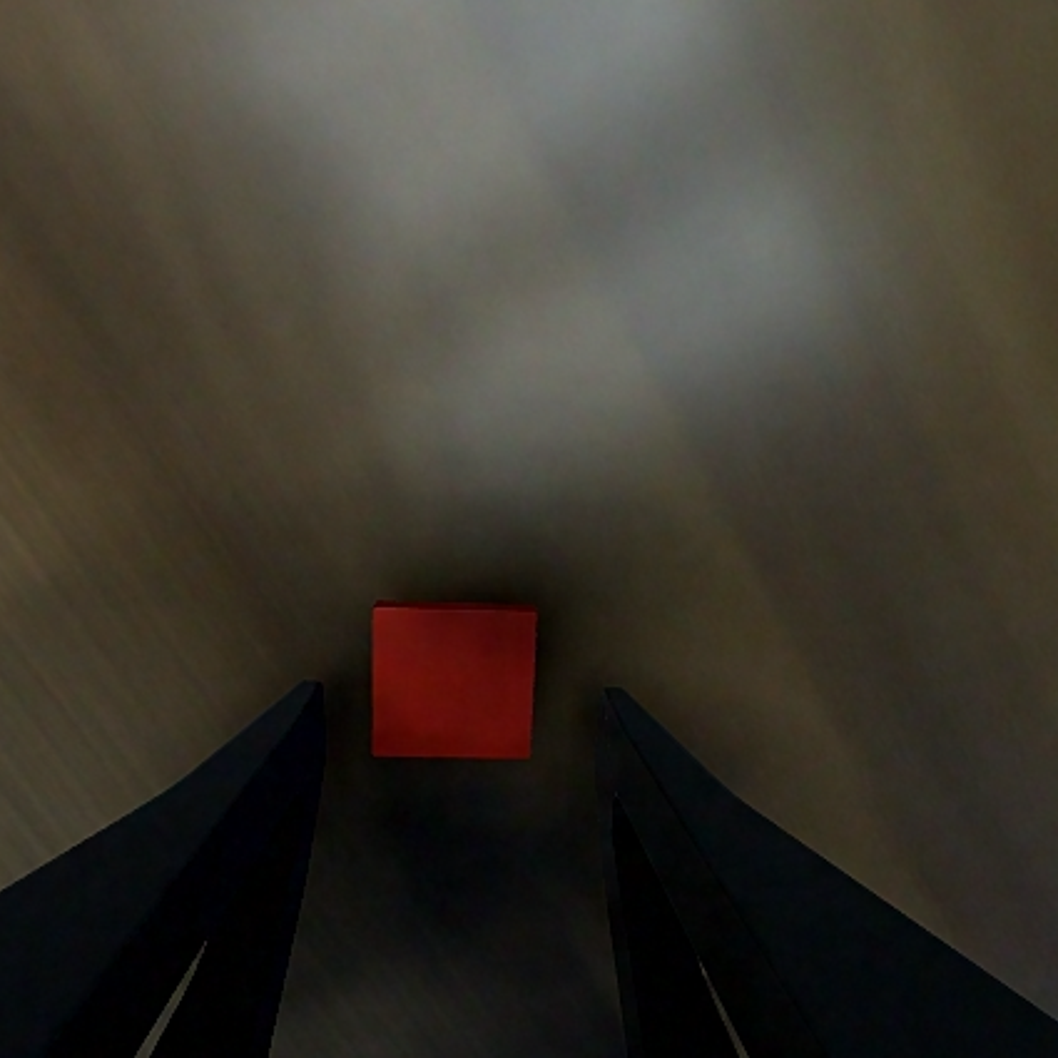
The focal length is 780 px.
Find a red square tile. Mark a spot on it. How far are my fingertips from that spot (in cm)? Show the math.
Where the fingertips would meet: pixel (462, 718), depth: about 11.3 cm
Red square tile: pixel (424, 675), depth: about 12.3 cm
Ahead = object depth - fingertip depth = 12.3 - 11.3 = 1.0 cm
Right of the fingertips: about -0.7 cm
Down from the fingertips: about -0.3 cm
Total distance = sqrt(ahead^2 + right^2 + down^2) = sqrt(1.0^2 + (-0.7)^2 + (-0.3)^2) = 1.3 cm
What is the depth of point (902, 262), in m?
0.116
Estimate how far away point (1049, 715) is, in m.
0.132
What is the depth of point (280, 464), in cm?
12.0
